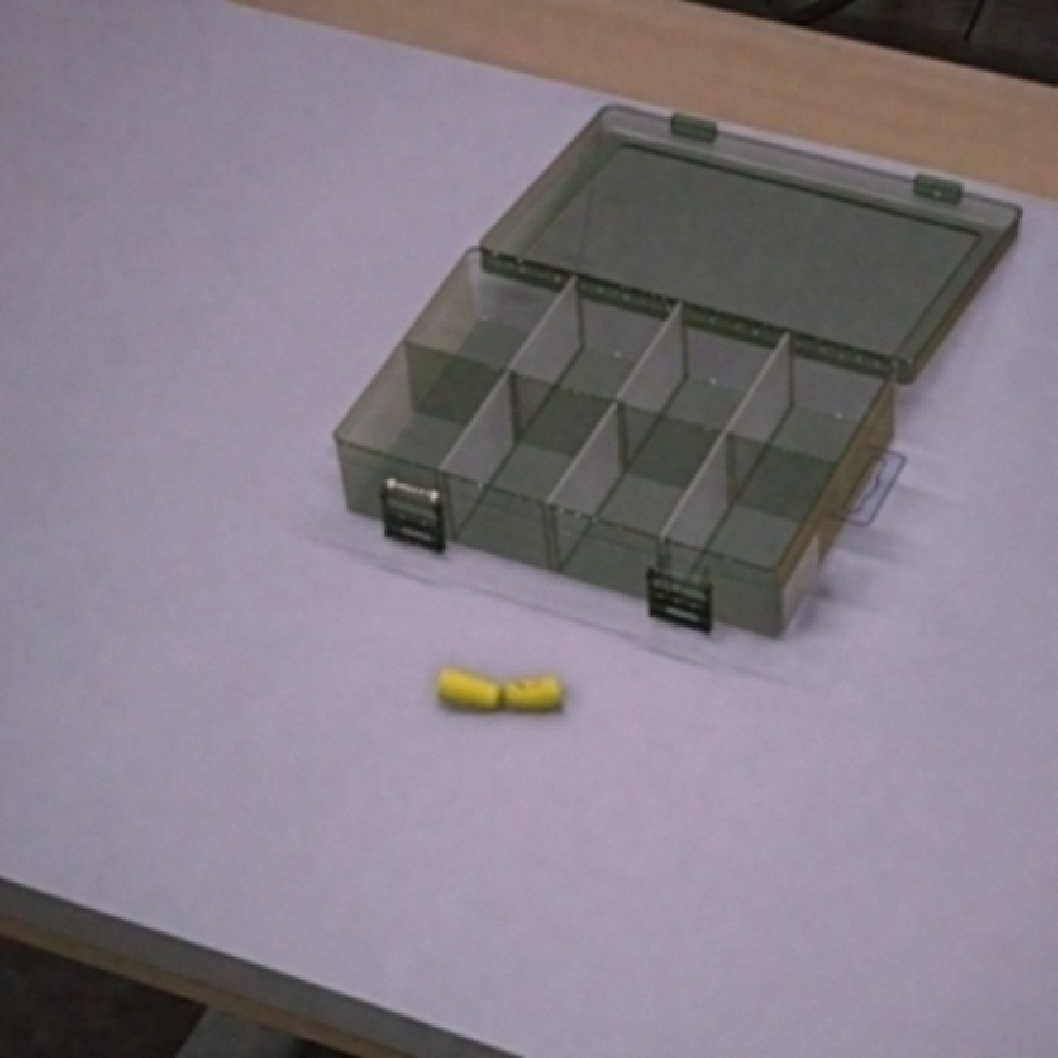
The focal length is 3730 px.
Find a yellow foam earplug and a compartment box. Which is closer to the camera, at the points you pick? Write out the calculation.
Yellow foam earplug: at (544, 695), depth: about 143.5 cm
Compartment box: at (607, 207), depth: about 162.4 cm
Compare the depths: 143.5 < 162.4
Closer to the camera: yellow foam earplug
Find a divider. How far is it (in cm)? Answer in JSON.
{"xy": [658, 371], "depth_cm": 153.3}
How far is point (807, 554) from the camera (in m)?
1.46
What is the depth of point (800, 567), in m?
1.45
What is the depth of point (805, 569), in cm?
145.9
